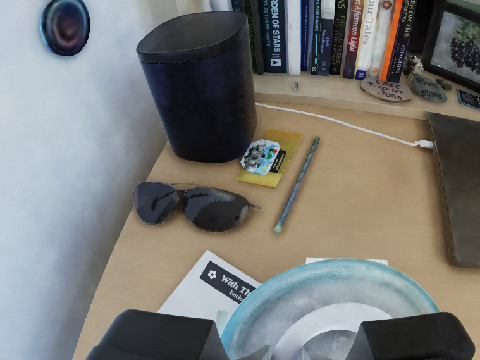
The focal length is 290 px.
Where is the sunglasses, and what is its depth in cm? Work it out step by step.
Location: (217, 207)
Opposite edges: (194, 225), (198, 184)
Span in the image = √((198 - 194)² + (225 - 184)²) = 41 px
Physical span ≈ 4.5 cm
Distance = focal length × physical span / span in the image = 290 × 4.5 / 41 = 31.8 cm
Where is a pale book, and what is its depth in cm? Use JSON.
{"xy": [324, 50], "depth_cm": 43.0}
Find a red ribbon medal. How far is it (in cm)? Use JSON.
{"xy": [62, 28], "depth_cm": 25.3}
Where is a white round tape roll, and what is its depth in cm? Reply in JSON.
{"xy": [348, 317], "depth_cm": 13.3}
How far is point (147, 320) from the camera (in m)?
0.045
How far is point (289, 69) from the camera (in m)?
0.466
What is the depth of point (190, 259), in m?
0.289
